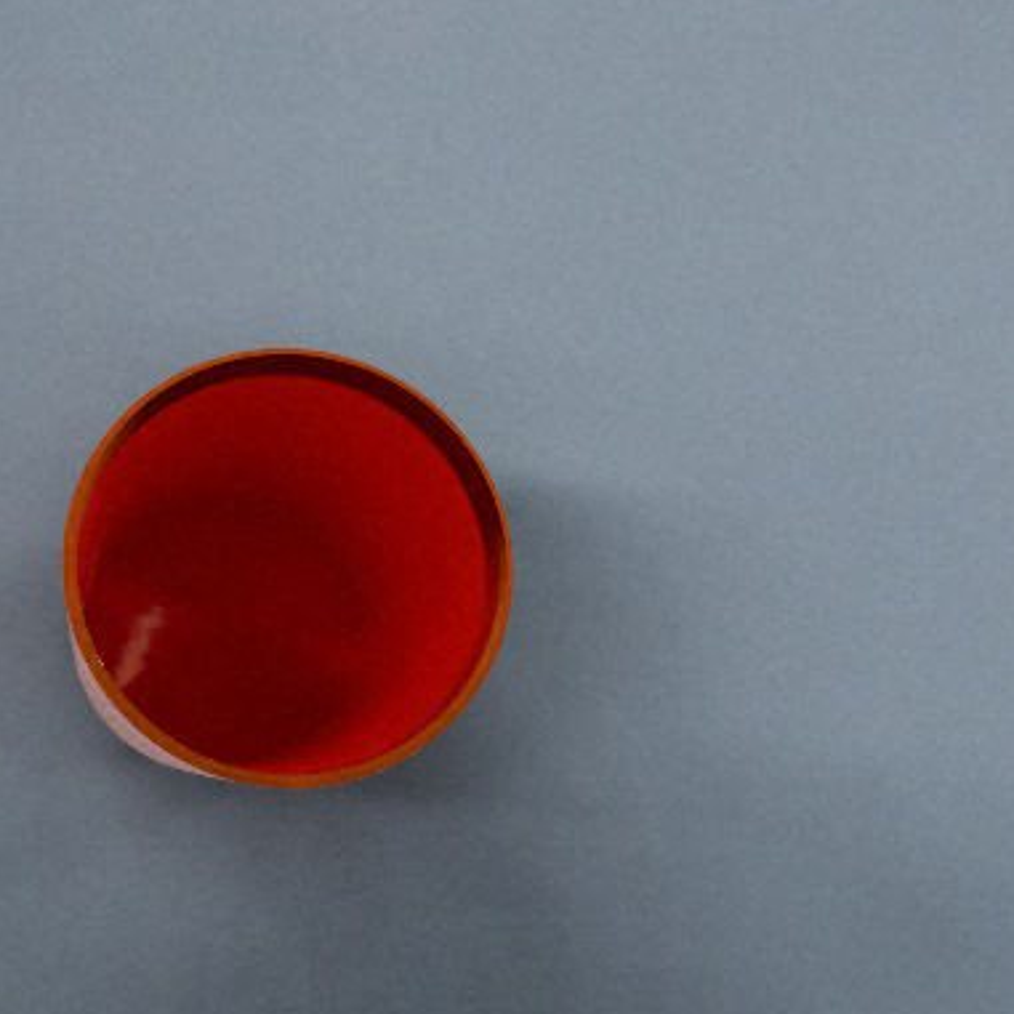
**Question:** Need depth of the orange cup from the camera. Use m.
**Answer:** 0.373

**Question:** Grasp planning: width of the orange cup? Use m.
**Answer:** 0.068

